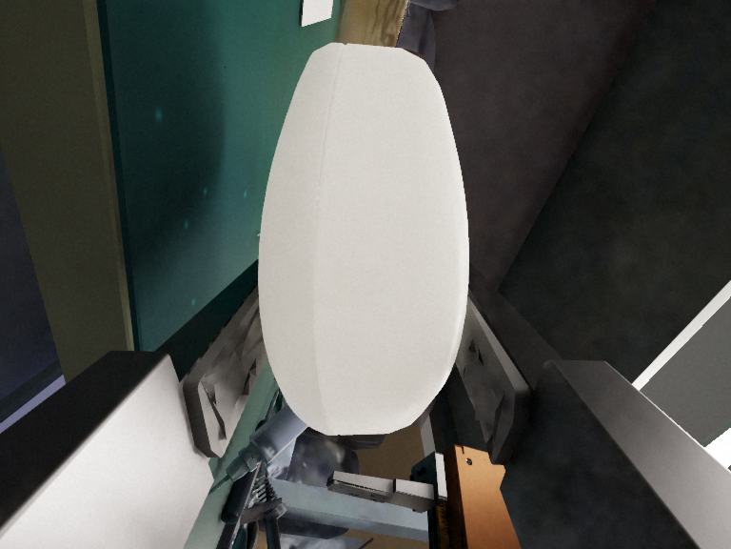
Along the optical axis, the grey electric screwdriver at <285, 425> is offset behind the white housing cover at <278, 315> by 255 millimeters.
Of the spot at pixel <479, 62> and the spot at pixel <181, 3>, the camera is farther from the spot at pixel <479, 62>.
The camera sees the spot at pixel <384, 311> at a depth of 43 millimeters.
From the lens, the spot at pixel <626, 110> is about 548 millimeters away.
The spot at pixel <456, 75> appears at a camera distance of 606 millimeters.
